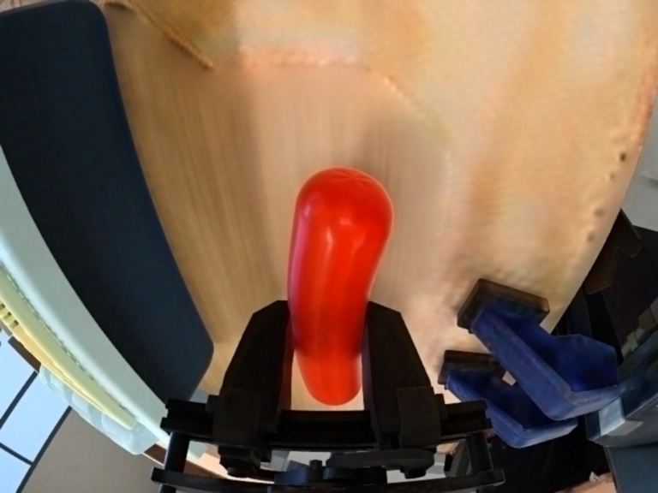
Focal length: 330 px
What distance separates the red sausage shaped toy at (346, 201) from the camera? Answer in cm.
7.6 cm
Along the viewing direction, how far away is the spot at pixel (152, 417)? Answer in cm.
11.9 cm
Is the spot at pixel (151, 227) further away from the camera than the spot at pixel (42, 195)? (Y/N)
Y
